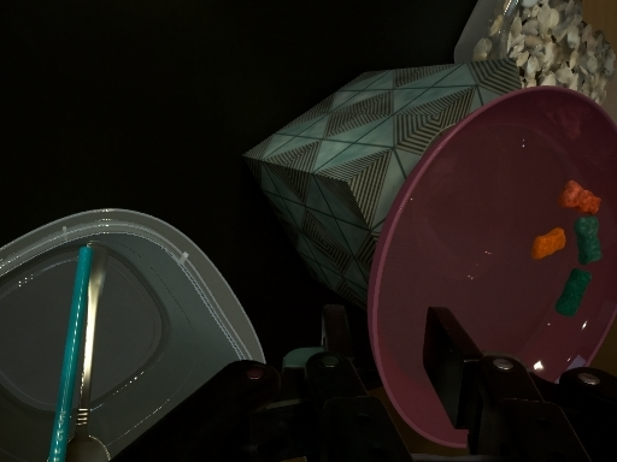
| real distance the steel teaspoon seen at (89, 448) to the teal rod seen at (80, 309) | 7.4 centimeters |
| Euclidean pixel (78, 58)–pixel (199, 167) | 9.0 centimeters |
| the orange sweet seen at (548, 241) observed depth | 27.7 centimeters |
